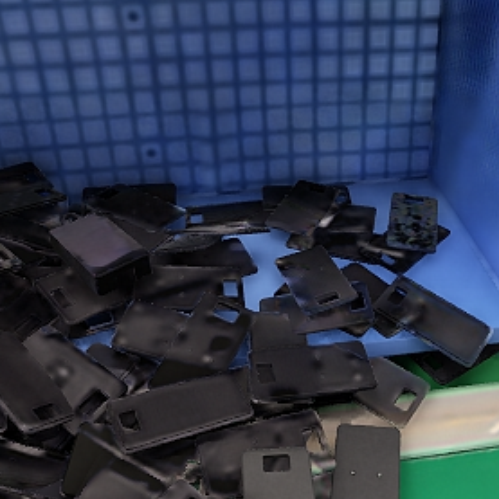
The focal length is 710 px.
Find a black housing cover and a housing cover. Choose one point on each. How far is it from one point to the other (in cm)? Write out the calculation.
Black housing cover: at (368, 492), depth ≈ 36.0 cm
Housing cover: at (197, 413), depth ≈ 36.0 cm
Difference in the image plane ≈ 9.6 cm
Depth difference = 36.0 − 36.0 = 0.0 cm
Straight-line distance = √(difference in the image plane² + depth difference²) = √(9.6² + 0.0²) = 9.6 cm
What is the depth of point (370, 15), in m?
0.510
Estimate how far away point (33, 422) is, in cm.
33.8
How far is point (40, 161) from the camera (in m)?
0.519
